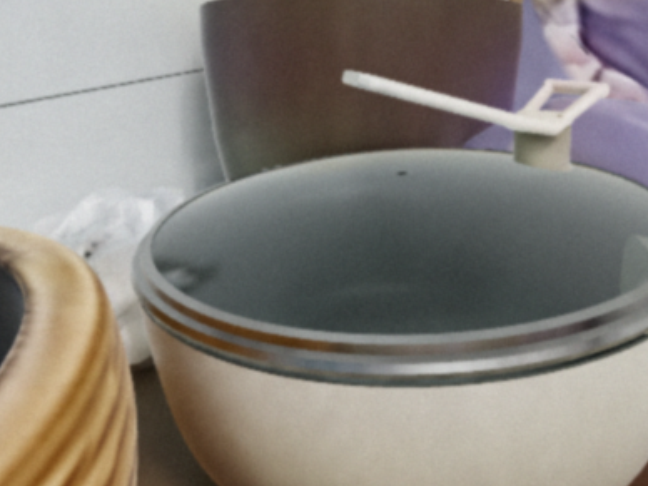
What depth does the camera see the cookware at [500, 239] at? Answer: 28.5cm
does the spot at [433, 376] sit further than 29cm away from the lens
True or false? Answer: false
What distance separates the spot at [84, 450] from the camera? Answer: 18.1cm
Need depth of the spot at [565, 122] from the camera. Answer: 36.3cm
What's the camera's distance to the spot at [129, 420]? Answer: 22.6cm
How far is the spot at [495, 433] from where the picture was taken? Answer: 23.9cm
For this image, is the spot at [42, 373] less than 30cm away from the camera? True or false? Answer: true
